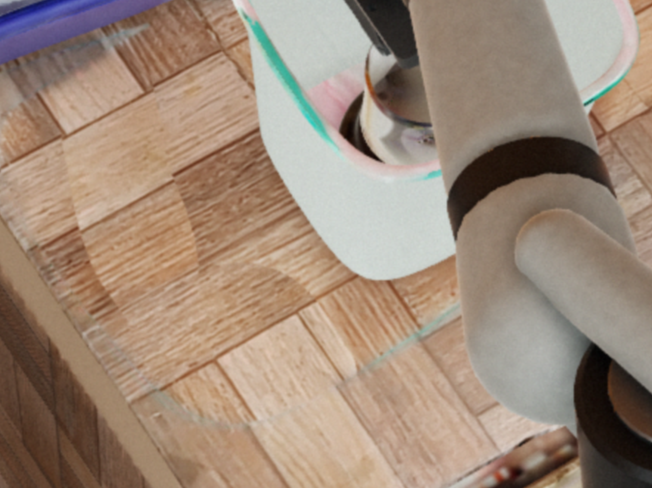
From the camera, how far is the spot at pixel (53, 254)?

1.68m

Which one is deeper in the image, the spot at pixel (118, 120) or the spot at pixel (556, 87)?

the spot at pixel (118, 120)

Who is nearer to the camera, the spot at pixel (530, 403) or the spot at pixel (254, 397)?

the spot at pixel (530, 403)

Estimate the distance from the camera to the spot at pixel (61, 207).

1.69m

